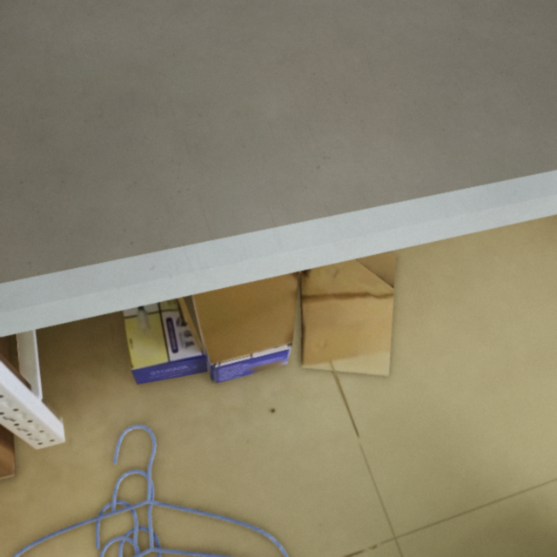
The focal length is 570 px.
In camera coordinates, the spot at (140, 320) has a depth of 95.6 cm.
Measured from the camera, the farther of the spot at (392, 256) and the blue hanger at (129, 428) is the spot at (392, 256).
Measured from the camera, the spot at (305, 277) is 110.6 cm away.
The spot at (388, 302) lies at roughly 109.3 cm from the camera.
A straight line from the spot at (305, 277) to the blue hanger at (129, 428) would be 42.1 cm long.
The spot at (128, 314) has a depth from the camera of 96.0 cm.
